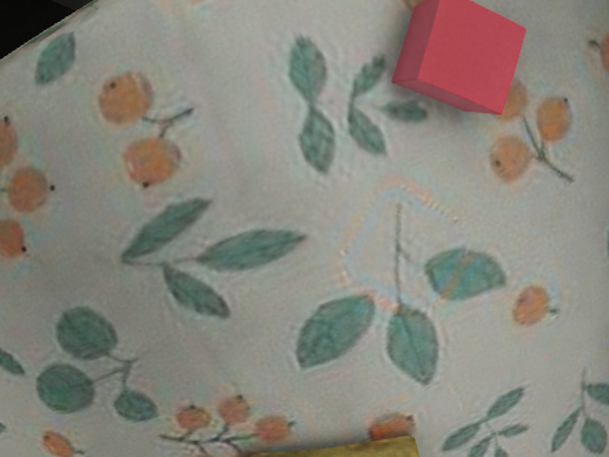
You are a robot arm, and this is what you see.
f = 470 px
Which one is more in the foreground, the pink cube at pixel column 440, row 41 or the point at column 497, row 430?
The pink cube at pixel column 440, row 41.
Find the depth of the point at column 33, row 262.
19.0 centimeters.
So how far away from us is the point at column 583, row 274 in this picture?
21.5 centimeters.
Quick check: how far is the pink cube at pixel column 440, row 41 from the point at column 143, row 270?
15.2 centimeters.
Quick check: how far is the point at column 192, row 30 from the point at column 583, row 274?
21.9 centimeters.
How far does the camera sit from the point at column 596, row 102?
19.2 centimeters.
